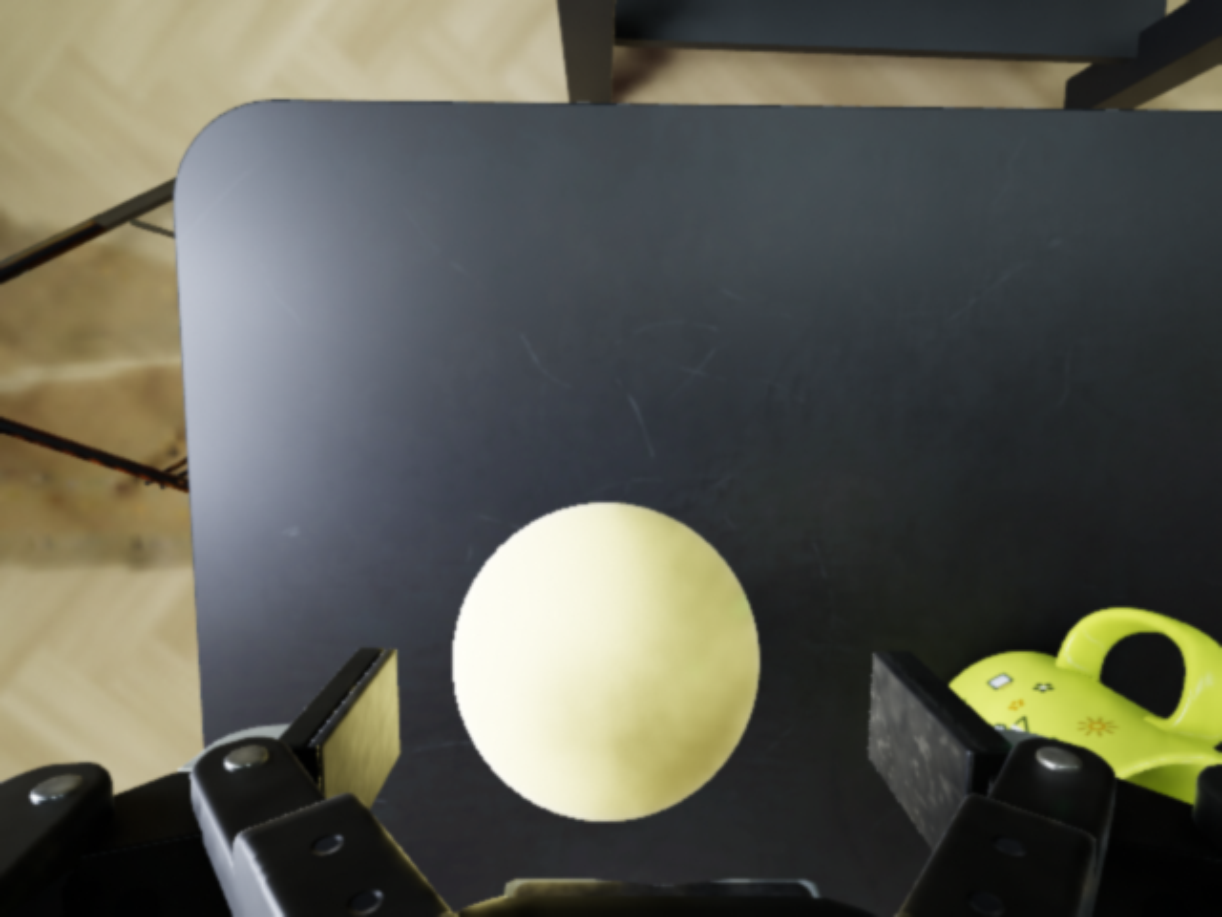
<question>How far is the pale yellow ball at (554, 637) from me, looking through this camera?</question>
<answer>14.3 cm</answer>
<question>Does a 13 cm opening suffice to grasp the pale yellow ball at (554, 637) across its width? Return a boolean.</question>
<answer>true</answer>
